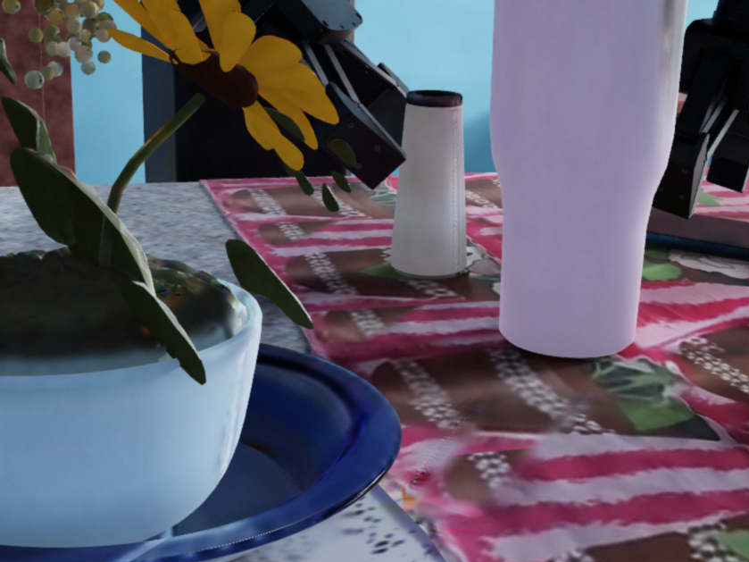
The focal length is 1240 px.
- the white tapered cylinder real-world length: 10.6 centimeters
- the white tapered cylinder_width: 3.9 centimeters
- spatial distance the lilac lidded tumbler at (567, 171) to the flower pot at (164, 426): 26.0 centimeters
